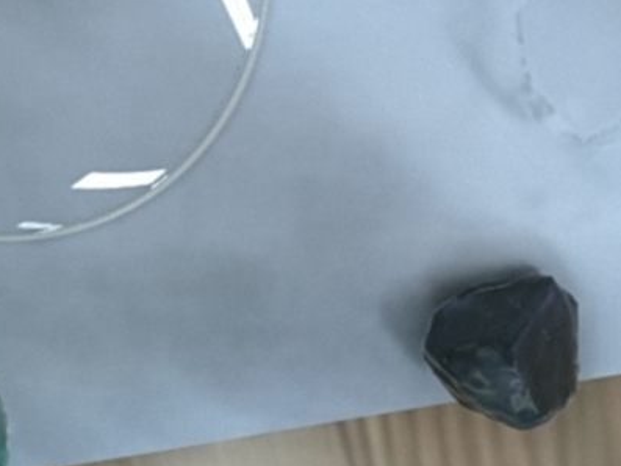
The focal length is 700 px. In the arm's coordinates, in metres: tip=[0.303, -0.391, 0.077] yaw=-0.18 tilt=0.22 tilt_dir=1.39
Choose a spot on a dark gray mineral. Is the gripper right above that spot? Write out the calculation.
Dark gray mineral: pixel (485, 336)
Spot straight below the gripper: (353, 255)
Gap right in the picture ≈ 0.021 m
Gap up in the picture ≈ -0.008 m
Picture right, in the arm's axes = (cos(yaw), sin(yaw)) = (cos(-0.18), sin(-0.18)) = (0.984, -0.179)
Picture up, in the arm's axes = (-sin(yaw), cos(yaw)) = (0.179, 0.984)
Move = gap right × picture right + gap up × picture up = 0.021 × (0.984, -0.179) + (-0.008) × (0.179, 0.984) = (0.019, -0.012) m
New position = tip + move = (0.303, -0.391) + (0.019, -0.012) = (0.322, -0.403) m
Length of the move = √(0.019² + (-0.012)²) = 0.022 m
Lined up (within 0.02 m)? 0.022 ≥ 0.02, so no
